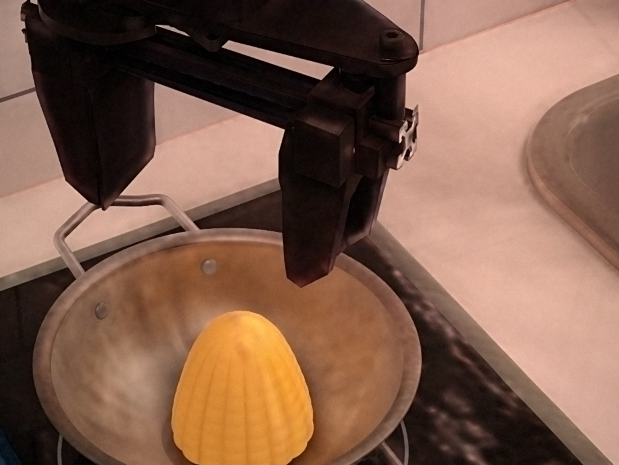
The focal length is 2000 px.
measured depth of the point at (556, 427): 52.6 cm
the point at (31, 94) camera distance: 58.8 cm
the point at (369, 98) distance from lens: 42.3 cm
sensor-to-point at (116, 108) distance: 47.0 cm
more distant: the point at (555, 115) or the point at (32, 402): The point at (555, 115)
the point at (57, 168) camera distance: 61.0 cm
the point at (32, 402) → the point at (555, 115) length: 19.8 cm
